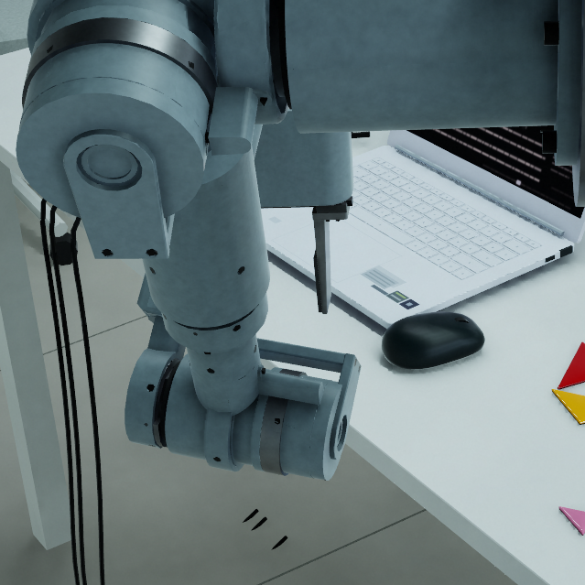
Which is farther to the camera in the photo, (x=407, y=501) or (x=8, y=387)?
(x=407, y=501)

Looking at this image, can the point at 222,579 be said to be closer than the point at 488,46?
No

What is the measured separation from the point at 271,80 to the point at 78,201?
0.102 meters

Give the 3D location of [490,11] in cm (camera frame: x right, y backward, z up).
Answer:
(8.3, -73.6, 11.8)

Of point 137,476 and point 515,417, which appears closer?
point 515,417

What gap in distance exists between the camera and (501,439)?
1.477m

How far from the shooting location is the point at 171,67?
2.439 feet

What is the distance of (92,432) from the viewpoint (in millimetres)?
2860

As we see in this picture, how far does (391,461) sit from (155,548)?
116.9 cm

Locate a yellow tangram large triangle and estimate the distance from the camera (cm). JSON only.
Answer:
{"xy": [582, 410], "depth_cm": 150.0}

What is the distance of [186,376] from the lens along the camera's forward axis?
1.113 meters

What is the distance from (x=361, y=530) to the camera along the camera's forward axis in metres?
2.577

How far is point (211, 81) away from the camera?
76.5cm

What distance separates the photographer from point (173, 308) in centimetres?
100.0

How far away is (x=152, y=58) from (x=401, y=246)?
1033mm

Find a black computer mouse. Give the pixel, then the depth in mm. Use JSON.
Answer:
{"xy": [423, 339], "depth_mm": 1574}

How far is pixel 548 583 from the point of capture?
1307 millimetres

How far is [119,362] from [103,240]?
2278 millimetres

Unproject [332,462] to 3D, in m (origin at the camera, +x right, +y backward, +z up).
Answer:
(0.027, -1.122, -0.112)
